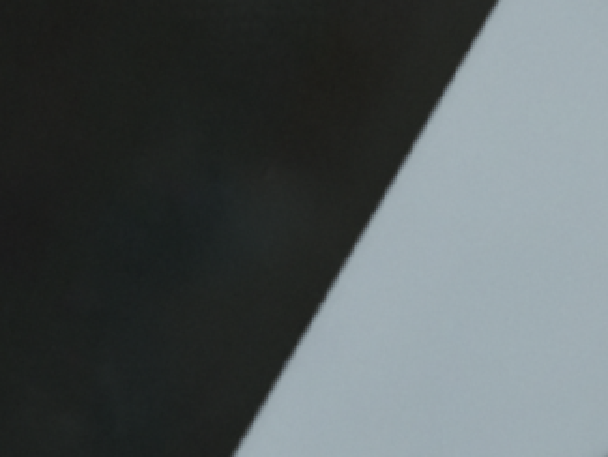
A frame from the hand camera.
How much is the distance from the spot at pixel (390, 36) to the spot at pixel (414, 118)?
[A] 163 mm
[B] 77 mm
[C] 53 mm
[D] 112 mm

B

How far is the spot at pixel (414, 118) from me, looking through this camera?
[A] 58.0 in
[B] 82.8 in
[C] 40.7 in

C

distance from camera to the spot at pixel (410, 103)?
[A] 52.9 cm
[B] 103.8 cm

B

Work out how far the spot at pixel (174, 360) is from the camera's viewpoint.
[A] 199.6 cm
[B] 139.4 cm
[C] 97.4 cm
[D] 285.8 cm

C

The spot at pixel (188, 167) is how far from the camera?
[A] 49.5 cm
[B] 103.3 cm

B

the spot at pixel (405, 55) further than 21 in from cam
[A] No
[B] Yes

B

